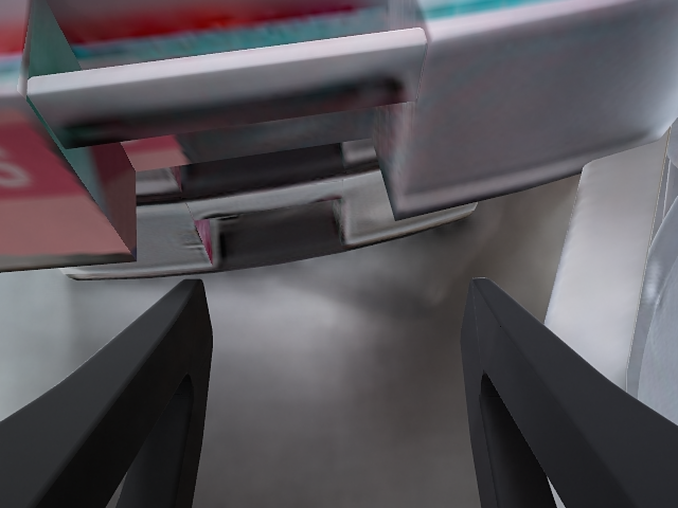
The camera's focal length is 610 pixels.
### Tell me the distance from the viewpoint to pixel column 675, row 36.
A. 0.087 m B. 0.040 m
A.

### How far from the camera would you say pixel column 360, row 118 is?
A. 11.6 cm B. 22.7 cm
A.

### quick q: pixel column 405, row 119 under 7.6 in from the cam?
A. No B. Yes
B.

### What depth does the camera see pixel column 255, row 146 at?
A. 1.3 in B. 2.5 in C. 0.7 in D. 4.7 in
D.

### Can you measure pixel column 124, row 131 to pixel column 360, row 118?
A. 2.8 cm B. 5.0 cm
B.

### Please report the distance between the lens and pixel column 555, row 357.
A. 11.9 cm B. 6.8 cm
B.

